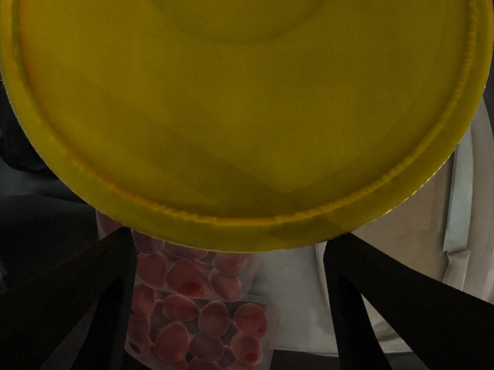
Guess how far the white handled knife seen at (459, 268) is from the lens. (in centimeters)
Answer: 24.5 cm.
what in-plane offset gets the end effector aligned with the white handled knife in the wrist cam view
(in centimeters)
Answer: 24.7 cm right and 15.4 cm down.
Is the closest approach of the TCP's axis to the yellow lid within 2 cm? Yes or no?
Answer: No.
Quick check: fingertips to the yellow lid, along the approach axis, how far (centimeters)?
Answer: 0.9 cm.
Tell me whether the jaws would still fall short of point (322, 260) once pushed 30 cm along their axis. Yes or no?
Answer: No.
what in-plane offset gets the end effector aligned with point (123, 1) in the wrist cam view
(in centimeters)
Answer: 3.0 cm left and 7.0 cm up.
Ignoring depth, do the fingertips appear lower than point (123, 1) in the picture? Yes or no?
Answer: Yes.
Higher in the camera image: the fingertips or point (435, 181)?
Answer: Point (435, 181).
